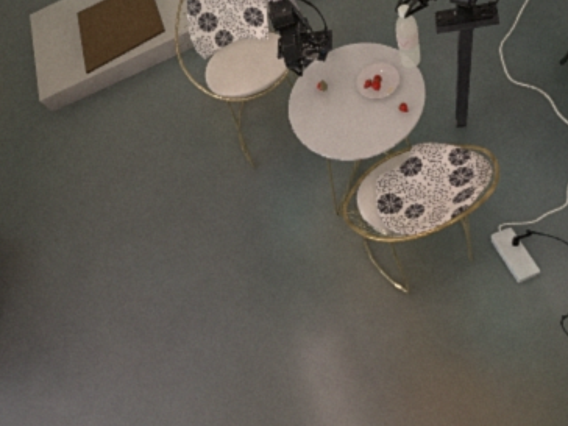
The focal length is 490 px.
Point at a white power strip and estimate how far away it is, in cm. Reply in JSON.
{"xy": [518, 270], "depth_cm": 209.5}
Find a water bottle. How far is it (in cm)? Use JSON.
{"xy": [408, 56], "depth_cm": 160.2}
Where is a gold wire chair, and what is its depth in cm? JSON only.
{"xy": [497, 177], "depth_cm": 156.4}
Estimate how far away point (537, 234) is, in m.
2.173
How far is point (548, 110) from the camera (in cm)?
238.4
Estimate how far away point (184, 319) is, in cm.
240.3
